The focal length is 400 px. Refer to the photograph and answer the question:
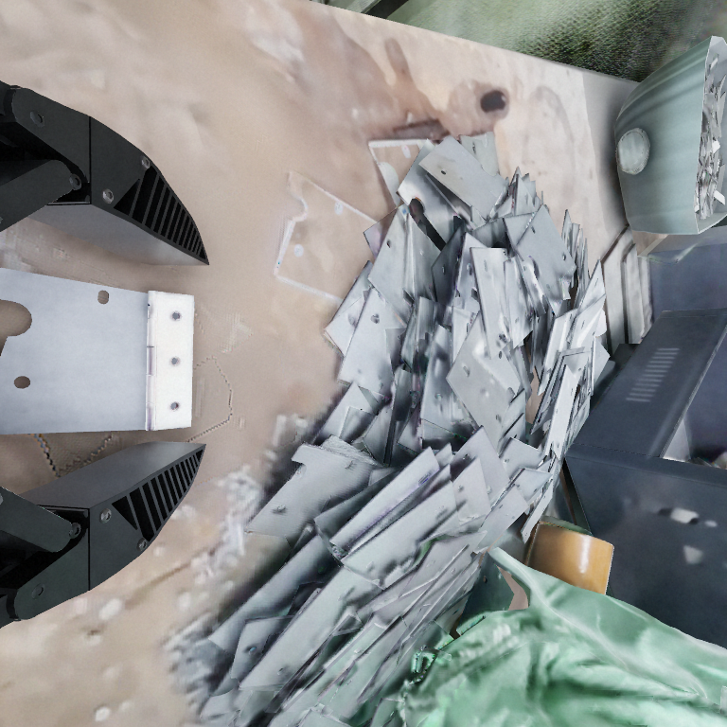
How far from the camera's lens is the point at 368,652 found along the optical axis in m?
0.22

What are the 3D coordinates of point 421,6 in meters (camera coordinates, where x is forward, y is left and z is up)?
(0.410, -0.059, 0.363)

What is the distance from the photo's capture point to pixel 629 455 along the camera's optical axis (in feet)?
1.24

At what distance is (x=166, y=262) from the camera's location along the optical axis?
0.524 feet

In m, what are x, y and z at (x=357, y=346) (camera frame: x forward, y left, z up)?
(0.241, 0.004, 0.010)

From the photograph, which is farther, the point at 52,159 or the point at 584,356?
the point at 584,356

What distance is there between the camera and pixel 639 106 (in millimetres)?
491

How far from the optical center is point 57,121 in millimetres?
92

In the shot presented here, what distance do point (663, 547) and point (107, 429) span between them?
1.588ft

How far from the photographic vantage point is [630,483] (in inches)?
14.77

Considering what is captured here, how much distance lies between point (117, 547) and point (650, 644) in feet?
1.03

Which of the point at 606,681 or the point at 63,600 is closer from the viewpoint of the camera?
the point at 63,600

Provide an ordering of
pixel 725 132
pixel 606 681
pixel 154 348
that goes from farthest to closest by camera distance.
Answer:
1. pixel 725 132
2. pixel 606 681
3. pixel 154 348

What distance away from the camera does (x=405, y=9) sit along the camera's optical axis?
42.3 centimetres

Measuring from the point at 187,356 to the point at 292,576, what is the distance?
0.396 feet

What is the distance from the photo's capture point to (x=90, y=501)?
0.11 m

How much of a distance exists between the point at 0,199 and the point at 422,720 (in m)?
0.31
